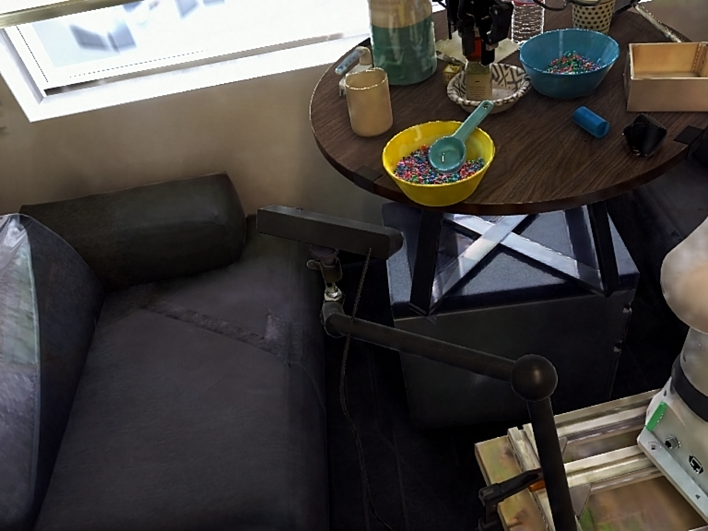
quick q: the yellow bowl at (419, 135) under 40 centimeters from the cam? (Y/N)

N.

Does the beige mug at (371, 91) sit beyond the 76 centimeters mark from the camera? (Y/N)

Y.

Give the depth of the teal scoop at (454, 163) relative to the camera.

101.5 centimeters or so.

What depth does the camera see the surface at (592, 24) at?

Estimated at 118.8 centimeters.

